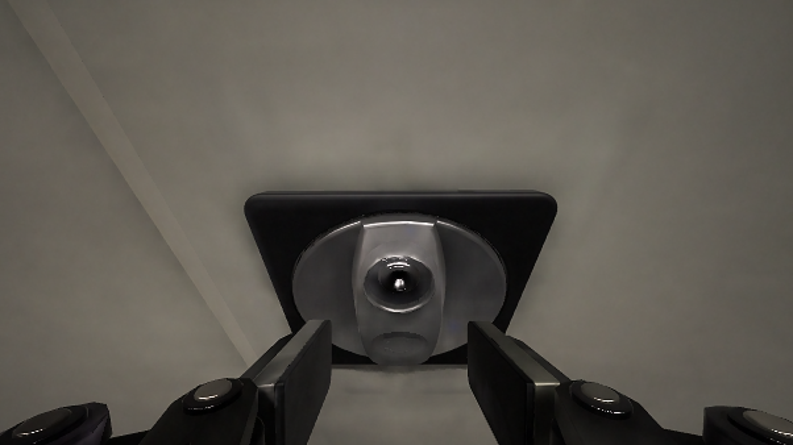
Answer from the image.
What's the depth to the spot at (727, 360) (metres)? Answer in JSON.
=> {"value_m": 0.123}
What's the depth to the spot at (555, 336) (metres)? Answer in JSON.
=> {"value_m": 0.113}
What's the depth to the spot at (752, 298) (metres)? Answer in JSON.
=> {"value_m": 0.097}
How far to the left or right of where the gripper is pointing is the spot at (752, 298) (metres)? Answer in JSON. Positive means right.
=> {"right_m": 0.133}
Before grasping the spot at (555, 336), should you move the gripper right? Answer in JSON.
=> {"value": true}
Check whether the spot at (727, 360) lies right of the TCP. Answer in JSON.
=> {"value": true}
